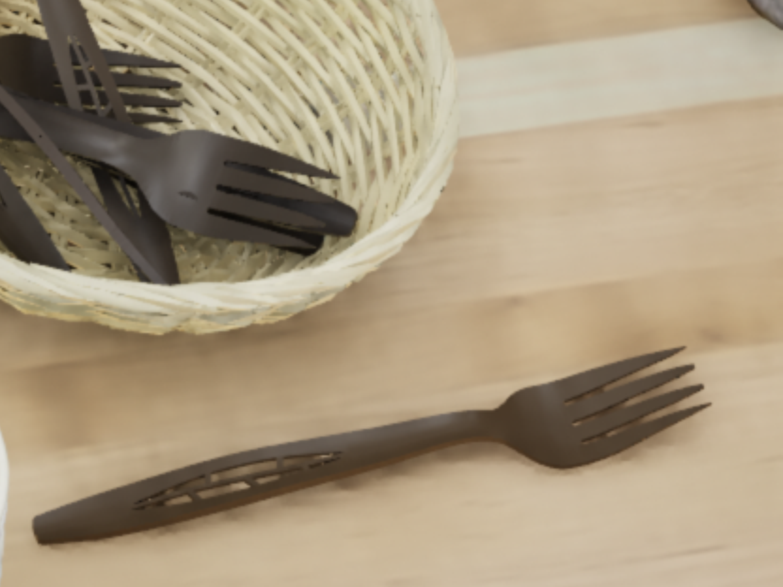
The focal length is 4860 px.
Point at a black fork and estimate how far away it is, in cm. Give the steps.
Position in the image: (537, 422)
Edge pixels: (59, 543), (703, 388)
Apparent size = √((703 − 59)² + (543 − 388)²) = 662 px
True size ≈ 16.2 cm
Distance from the camera = focal length × true size ÷ apparent size = 4860 × 16.2 ÷ 662 = 118.9 cm
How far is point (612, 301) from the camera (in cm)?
120.1
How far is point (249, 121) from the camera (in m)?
1.220
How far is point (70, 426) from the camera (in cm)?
116.5
